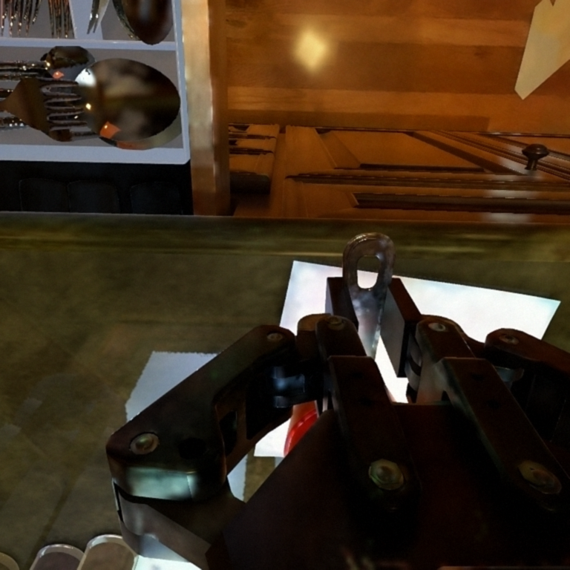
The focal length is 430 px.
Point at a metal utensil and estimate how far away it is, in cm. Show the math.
Pixel: (29, 89)
Opposite edges: (42, 130), (45, 78)
Span in pixels = √((45 − 42)² + (130 − 78)²) = 52 px
True span ≈ 3.8 cm
Distance from the camera = focal length × true span / span in pixels = 430 × 3.8 / 52 = 31.4 cm
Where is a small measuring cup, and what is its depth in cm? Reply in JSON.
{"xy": [371, 299], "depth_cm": 16.0}
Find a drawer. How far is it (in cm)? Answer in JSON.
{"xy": [205, 99], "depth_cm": 29.2}
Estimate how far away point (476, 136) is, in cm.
83.8
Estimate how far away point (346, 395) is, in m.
0.090
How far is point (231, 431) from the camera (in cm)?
10.8
